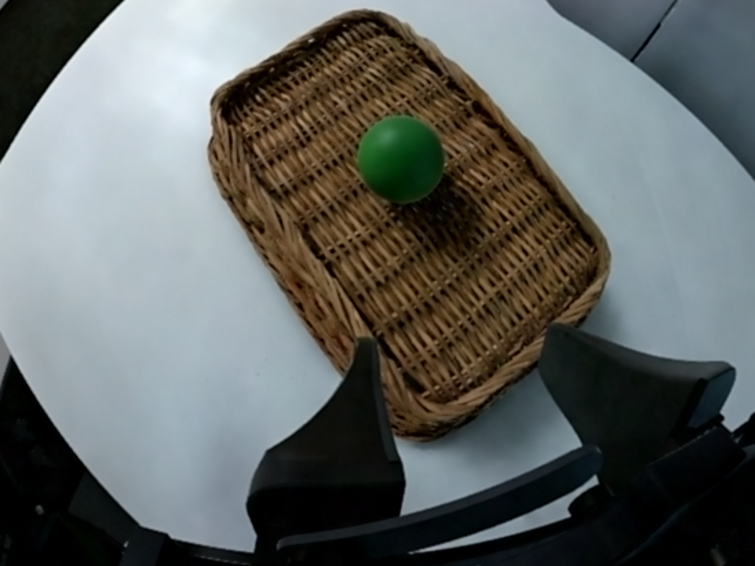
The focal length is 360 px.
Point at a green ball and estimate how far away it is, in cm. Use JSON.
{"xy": [396, 163], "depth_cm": 15.5}
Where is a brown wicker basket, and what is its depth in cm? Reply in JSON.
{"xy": [343, 207], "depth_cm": 20.1}
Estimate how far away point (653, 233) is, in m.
0.234
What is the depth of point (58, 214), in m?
0.294
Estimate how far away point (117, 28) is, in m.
0.352
